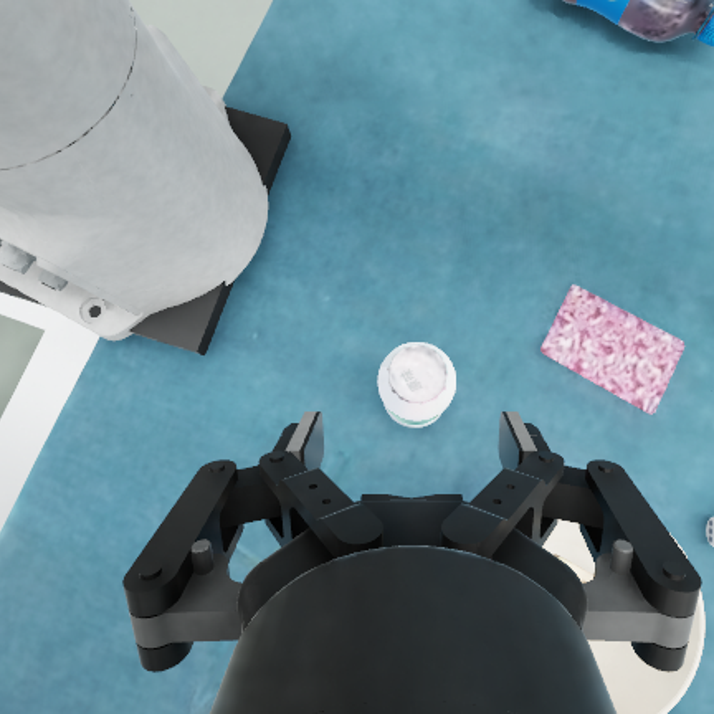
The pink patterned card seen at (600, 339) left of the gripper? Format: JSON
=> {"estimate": false}
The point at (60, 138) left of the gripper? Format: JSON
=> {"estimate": true}
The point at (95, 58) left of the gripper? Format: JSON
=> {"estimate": true}
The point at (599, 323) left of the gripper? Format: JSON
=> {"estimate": false}
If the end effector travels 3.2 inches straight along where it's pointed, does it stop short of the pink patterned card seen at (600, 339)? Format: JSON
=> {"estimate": true}
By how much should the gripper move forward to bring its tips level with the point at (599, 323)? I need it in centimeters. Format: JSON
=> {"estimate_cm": 13.1}
